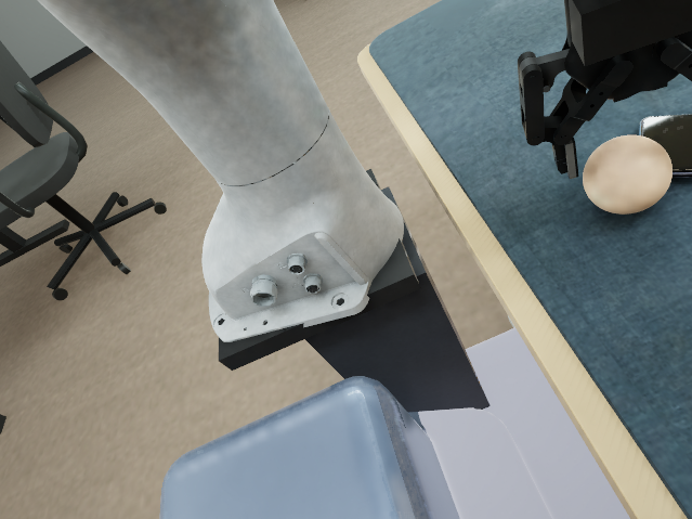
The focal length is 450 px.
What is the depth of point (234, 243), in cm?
38.5
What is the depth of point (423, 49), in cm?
68.2
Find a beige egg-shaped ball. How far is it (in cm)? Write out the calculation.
Location: (638, 163)
Edges: (627, 135), (627, 213)
Size in the image = 213 − 135 = 78 px
Physical size ≈ 6.0 cm
Distance from the camera = focal length × physical size ÷ size in the image = 450 × 6.0 ÷ 78 = 34.6 cm
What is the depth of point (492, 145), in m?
0.495
